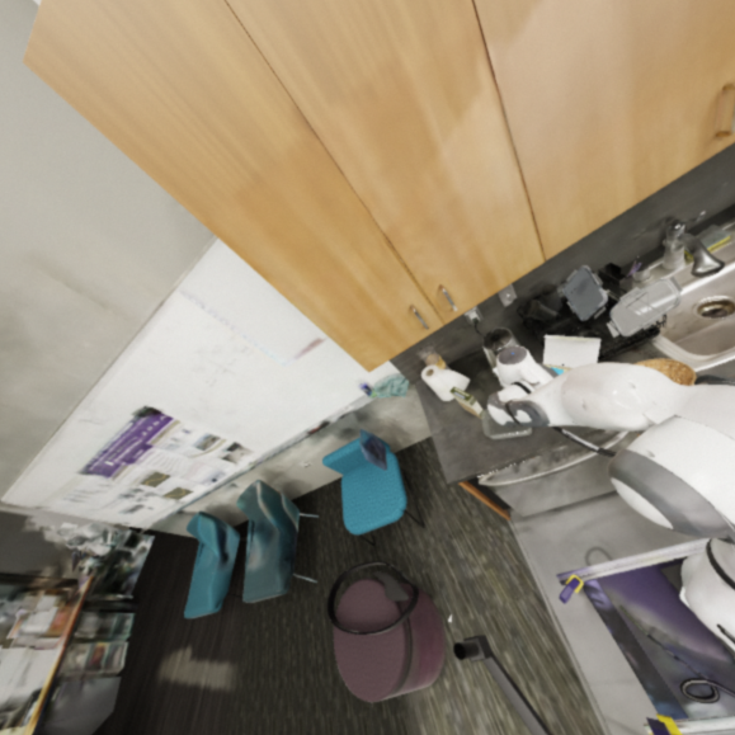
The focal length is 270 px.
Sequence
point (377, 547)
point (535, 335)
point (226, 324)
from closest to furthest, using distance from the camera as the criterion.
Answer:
point (535, 335), point (226, 324), point (377, 547)

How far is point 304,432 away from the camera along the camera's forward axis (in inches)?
80.69

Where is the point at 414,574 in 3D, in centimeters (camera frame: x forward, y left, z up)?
(180.1, -30.2, -142.5)

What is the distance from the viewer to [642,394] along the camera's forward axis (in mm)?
369

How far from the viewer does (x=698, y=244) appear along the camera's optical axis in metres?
0.933

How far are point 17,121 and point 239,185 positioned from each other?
0.910 meters

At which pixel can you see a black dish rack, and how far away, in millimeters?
[616,281], 1094 millimeters

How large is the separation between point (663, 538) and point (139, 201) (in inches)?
105.93

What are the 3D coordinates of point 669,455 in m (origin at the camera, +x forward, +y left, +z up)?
(0.324, -0.342, -0.102)

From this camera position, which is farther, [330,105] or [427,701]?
[427,701]

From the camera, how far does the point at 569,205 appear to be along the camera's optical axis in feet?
2.522

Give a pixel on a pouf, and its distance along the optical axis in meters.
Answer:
[384,673], 1.208 meters

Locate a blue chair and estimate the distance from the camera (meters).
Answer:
(372, 496), 1.809 meters

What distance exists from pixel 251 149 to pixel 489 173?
0.562 meters

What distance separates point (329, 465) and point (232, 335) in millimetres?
1146

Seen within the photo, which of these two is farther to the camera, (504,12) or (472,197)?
(472,197)

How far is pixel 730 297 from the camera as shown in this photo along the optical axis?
1.084 m

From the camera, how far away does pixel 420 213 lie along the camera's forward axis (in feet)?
2.387

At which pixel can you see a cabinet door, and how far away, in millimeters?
(395, 88), 567 millimeters

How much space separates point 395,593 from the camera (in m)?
1.354

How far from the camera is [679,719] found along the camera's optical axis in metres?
0.598
